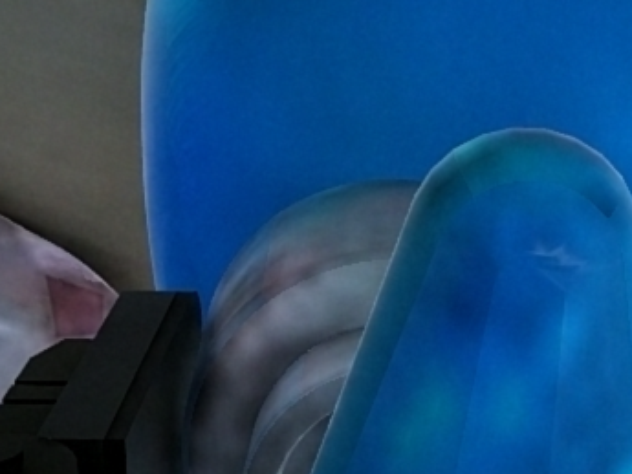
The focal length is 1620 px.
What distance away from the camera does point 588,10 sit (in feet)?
0.503

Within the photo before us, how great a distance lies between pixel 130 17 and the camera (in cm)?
36.3

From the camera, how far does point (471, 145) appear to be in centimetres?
8.4

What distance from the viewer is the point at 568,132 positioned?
0.494ft

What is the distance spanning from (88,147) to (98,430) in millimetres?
257

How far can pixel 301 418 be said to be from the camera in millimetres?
127

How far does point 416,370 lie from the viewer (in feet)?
0.272

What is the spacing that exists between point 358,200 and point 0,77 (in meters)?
0.236

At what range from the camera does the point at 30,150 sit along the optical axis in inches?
14.70

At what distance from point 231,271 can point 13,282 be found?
219mm

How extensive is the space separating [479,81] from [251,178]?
0.024m

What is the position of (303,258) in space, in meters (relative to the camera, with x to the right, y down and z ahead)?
(-0.001, 0.002, 0.137)

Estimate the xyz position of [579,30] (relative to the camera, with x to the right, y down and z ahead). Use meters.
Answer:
(0.025, -0.020, 0.153)

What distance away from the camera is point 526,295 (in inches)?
3.16

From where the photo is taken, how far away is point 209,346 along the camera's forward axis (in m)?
0.139

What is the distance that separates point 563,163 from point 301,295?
0.055 meters

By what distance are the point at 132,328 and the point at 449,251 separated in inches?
2.53

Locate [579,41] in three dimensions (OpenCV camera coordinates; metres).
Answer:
(0.025, -0.019, 0.153)
